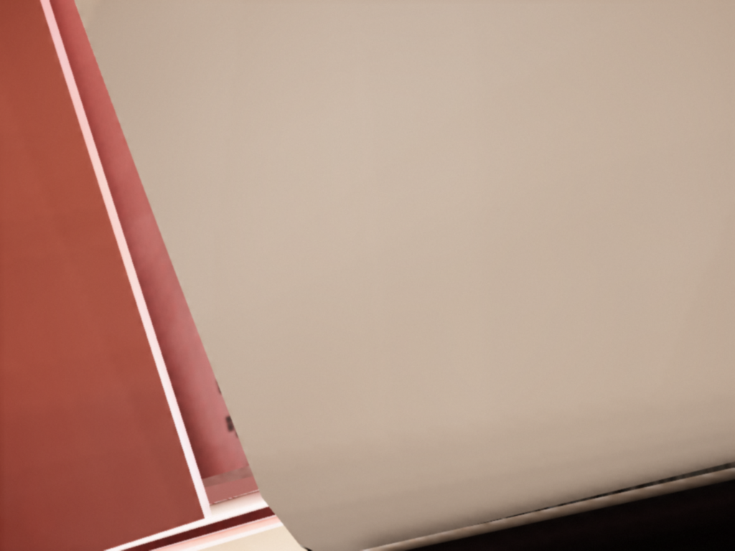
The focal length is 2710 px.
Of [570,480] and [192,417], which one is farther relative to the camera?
[192,417]

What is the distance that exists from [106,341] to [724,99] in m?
0.22

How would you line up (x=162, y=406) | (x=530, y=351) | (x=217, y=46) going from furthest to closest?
1. (x=162, y=406)
2. (x=217, y=46)
3. (x=530, y=351)

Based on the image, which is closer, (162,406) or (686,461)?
(686,461)

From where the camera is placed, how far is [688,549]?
0.45 metres

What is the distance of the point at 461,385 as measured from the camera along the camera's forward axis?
48.7cm

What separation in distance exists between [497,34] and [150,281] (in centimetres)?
19.5

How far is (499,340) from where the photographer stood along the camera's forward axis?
478 mm

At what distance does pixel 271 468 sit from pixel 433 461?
0.143 ft

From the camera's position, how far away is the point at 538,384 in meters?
0.47

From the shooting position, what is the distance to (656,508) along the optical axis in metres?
0.45

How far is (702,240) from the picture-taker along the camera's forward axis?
17.39 inches

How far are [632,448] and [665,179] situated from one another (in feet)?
0.17

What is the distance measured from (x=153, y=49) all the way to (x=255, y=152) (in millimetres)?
31

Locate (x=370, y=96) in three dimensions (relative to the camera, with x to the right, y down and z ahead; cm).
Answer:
(0.1, -3.2, 48.2)

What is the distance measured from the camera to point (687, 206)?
442 mm

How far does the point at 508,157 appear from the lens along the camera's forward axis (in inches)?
18.28

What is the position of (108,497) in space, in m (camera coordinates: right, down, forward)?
(-0.060, 0.052, 0.628)

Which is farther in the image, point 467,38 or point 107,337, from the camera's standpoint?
point 107,337

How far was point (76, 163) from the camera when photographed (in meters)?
0.61

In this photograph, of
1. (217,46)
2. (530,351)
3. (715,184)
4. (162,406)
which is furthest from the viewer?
(162,406)

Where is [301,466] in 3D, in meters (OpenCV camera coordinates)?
(-0.013, 0.037, 0.522)

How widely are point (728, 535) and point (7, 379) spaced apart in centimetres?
25.1
